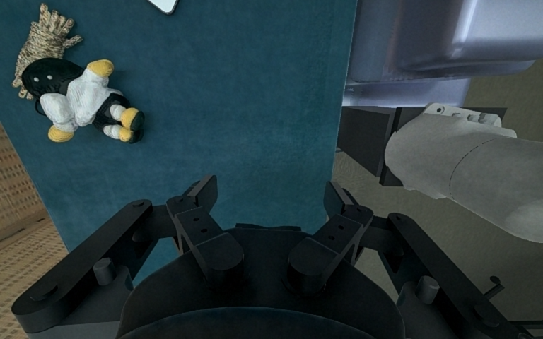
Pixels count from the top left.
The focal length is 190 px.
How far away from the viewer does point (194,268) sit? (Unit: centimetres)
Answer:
6.5 cm.
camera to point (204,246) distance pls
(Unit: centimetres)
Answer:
6.3 cm.
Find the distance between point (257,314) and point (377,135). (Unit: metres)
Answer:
0.482 m.
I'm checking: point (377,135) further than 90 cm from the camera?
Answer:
No.
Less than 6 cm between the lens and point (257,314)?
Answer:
Yes.
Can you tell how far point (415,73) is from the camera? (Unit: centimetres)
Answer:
45.4 cm.
